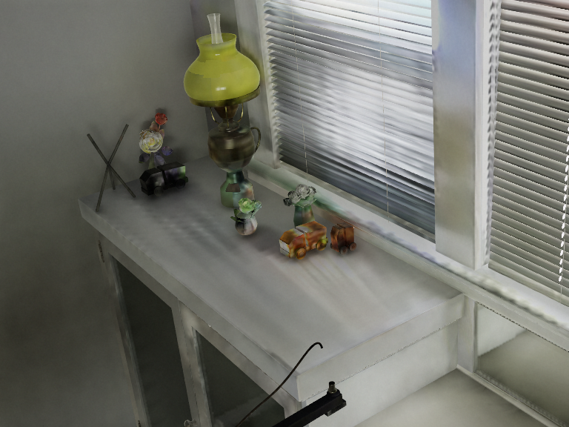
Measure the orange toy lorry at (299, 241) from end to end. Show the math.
True span ~ 12.4 cm
Edge pixels: (280, 250), (326, 230)
Span in the image = sqrt((326 - 280)**2 + (250 - 230)**2) = 50 px
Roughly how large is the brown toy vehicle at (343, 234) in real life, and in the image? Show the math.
True span ~ 7.9 cm
Edge pixels: (343, 222), (343, 254)
Span in the image = 254 - 222 = 32 px
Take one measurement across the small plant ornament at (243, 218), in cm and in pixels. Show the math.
True span ~ 9.4 cm
Edge pixels: (240, 234), (248, 199)
Span in the image = sqrt((248 - 240)**2 + (234 - 199)**2) = 36 px
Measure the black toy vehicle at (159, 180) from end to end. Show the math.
True span ~ 13.7 cm
Edge pixels: (140, 187), (185, 172)
Span in the image = sqrt((185 - 140)**2 + (187 - 172)**2) = 47 px
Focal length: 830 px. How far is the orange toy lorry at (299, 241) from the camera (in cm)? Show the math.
Distance = focal length * true span / span in the image = 830 * 12.4 / 50 = 205.8 cm
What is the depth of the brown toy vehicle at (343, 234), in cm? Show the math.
Distance = focal length * true span / span in the image = 830 * 7.9 / 32 = 204.9 cm
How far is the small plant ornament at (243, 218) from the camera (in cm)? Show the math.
Distance = focal length * true span / span in the image = 830 * 9.4 / 36 = 216.7 cm
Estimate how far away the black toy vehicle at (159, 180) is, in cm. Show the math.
Distance = focal length * true span / span in the image = 830 * 13.7 / 47 = 241.9 cm
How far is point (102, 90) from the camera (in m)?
2.424
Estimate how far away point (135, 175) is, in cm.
257.4
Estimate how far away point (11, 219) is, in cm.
239.4
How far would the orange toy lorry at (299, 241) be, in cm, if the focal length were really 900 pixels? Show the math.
Distance = focal length * true span / span in the image = 900 * 12.4 / 50 = 223.2 cm
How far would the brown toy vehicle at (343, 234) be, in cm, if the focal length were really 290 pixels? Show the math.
Distance = focal length * true span / span in the image = 290 * 7.9 / 32 = 71.6 cm
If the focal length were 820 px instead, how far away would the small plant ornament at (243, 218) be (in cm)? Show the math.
Distance = focal length * true span / span in the image = 820 * 9.4 / 36 = 214.1 cm
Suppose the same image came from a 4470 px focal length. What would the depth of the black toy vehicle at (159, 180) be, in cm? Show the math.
Distance = focal length * true span / span in the image = 4470 * 13.7 / 47 = 1303.0 cm
